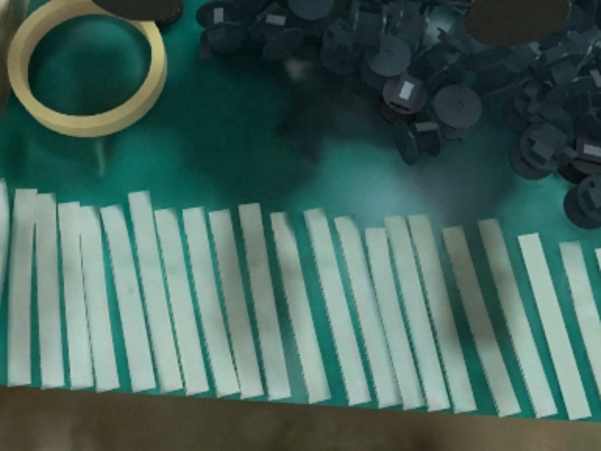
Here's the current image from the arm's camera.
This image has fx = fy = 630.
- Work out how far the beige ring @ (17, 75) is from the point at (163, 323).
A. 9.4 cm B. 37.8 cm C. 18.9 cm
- C. 18.9 cm
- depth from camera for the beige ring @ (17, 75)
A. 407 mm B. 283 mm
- A. 407 mm
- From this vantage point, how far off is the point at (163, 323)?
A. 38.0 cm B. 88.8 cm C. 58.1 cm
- A. 38.0 cm
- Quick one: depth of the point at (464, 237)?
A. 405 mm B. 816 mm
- A. 405 mm
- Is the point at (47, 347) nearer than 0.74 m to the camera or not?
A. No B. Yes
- B. Yes
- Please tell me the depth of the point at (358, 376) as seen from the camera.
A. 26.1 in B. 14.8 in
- B. 14.8 in
